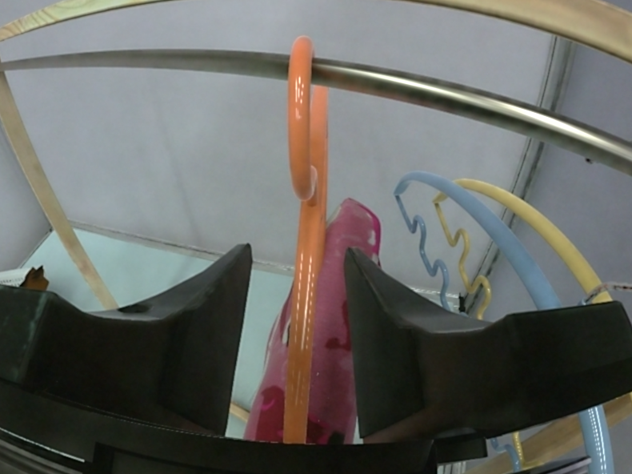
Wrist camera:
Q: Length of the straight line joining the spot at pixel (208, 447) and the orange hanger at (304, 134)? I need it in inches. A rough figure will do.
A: Around 4 in, point to point.
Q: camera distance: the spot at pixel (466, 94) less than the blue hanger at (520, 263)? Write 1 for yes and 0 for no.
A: 1
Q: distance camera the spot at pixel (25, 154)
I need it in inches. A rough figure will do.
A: The spot at pixel (25, 154) sits about 13 in away.
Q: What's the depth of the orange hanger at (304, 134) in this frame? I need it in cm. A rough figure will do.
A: Around 10 cm.
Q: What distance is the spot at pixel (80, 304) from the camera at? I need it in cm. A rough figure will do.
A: 69 cm or so.
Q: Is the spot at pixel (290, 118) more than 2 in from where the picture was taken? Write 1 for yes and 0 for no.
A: 1
